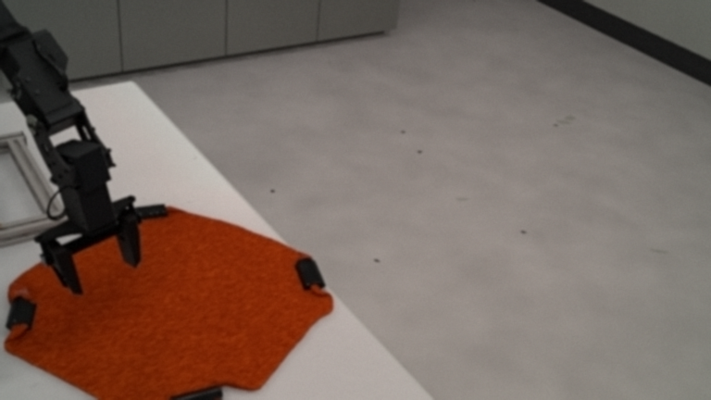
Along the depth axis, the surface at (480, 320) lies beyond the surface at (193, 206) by 0.99 m.
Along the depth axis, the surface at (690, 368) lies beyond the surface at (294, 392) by 1.17 m.
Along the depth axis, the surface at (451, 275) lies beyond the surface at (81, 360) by 1.38 m.
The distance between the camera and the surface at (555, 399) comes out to 1.83 m.
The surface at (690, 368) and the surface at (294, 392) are 1.47 m apart.
